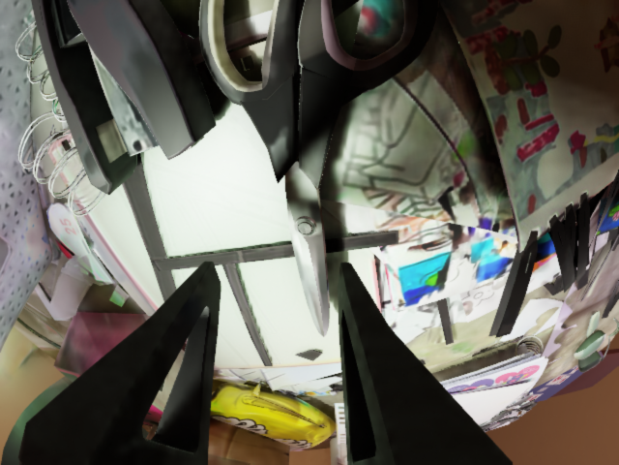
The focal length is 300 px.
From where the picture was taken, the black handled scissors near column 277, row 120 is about 96 millimeters away.
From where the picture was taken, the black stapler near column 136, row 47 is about 69 millimeters away.
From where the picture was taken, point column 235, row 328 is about 199 millimeters away.
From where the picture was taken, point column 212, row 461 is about 302 millimeters away.
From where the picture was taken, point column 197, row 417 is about 75 millimeters away.
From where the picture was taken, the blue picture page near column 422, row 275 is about 159 millimeters away.
